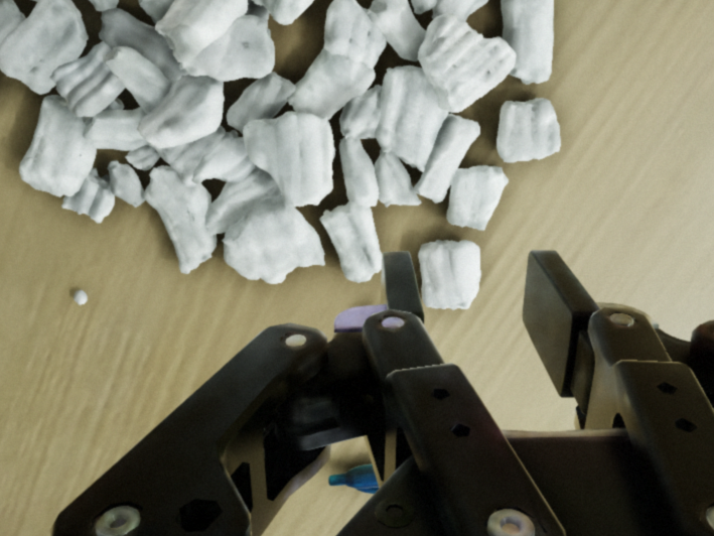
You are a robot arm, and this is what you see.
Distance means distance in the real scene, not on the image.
[INFO] the spot at pixel (473,0) distance from the spot at pixel (252,76): 7.8 cm.
[INFO] the spot at pixel (285,505) distance from the spot at pixel (188,29): 21.7 cm.
[INFO] the spot at pixel (286,312) distance from the spot at pixel (204,18): 11.9 cm.
[INFO] camera proximity the spot at pixel (188,29) vs the spot at pixel (286,312): The spot at pixel (188,29).
